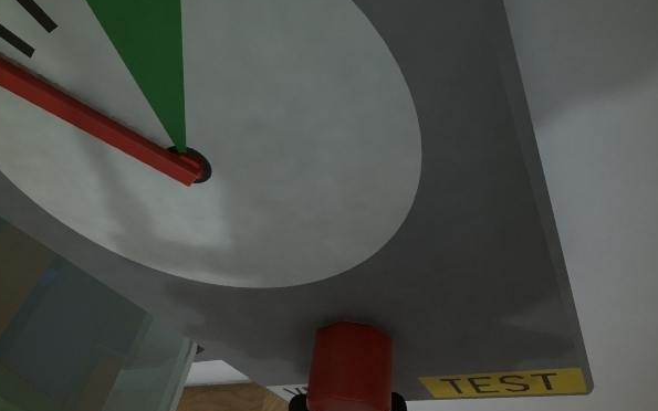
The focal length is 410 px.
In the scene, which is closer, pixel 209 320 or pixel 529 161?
pixel 529 161

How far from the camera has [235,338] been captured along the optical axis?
112 mm

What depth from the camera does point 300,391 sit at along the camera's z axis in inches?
5.40

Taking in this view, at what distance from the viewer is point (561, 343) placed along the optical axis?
0.298ft

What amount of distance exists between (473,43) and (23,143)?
68 millimetres

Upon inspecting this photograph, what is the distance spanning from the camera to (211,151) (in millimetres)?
62

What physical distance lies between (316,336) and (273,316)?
1.2 cm

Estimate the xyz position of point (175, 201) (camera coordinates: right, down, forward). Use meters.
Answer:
(-0.027, -0.001, 0.071)

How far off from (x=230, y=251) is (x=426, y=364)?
6.2 centimetres

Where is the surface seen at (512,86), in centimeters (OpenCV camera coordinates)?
(2.2, -1.4, 4.9)

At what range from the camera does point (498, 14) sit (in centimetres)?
4.4

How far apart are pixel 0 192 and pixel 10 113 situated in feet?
0.08

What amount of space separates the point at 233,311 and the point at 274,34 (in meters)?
0.07

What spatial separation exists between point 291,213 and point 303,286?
0.92 inches

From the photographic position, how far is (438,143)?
0.06m

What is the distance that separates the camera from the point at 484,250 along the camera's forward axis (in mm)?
71

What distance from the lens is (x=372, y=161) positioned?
5.9 cm

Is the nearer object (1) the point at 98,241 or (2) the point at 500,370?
(1) the point at 98,241

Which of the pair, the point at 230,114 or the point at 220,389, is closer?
the point at 230,114

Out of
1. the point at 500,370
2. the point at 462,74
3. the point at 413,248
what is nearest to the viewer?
the point at 462,74

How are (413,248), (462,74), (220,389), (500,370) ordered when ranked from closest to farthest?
(462,74), (413,248), (500,370), (220,389)

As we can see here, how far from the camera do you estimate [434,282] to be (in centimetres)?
8.0

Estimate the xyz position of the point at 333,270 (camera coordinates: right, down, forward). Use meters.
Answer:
(0.001, 0.013, 0.081)
